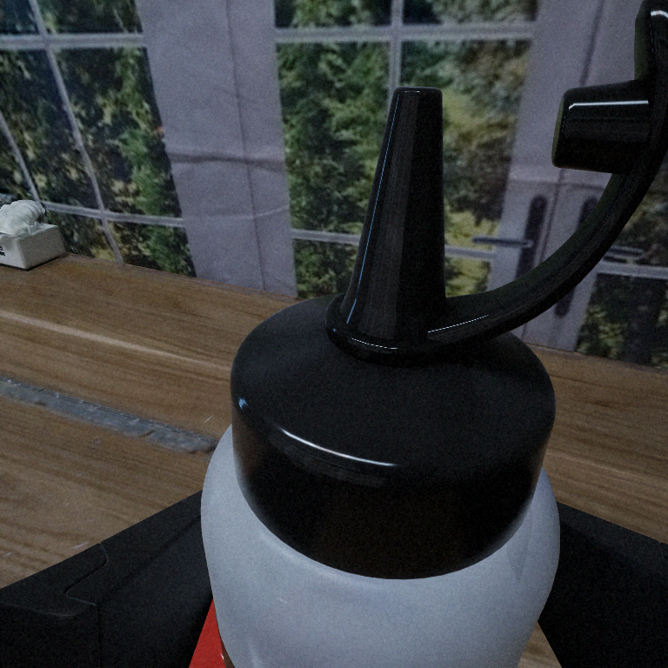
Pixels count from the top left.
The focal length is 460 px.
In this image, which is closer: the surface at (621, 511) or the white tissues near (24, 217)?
the surface at (621, 511)
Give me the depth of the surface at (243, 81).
48.2 cm
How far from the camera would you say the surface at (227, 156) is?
53.2 cm
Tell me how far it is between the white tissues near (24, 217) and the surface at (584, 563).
76.6 cm
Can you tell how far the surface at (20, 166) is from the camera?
65.7 cm
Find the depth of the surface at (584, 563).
7.4 cm
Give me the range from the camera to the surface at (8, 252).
63.8 cm
